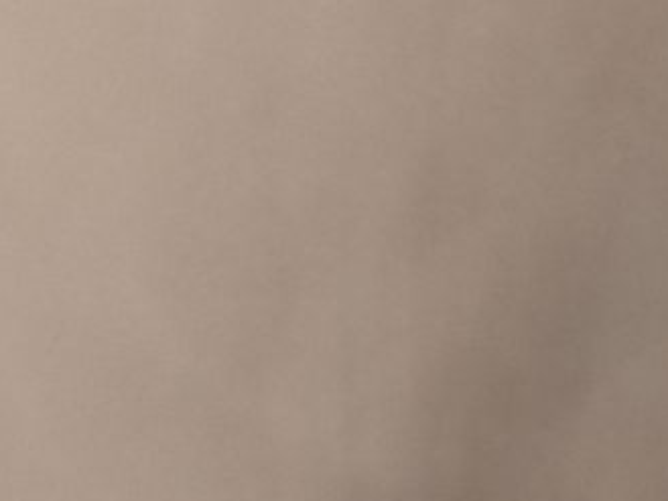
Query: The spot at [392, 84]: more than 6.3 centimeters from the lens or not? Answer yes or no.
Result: yes
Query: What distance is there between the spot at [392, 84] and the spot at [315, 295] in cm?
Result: 1.8
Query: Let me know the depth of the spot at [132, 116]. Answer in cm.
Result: 8.6
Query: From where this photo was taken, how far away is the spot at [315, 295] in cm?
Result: 9.9
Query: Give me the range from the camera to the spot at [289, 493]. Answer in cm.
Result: 11.4
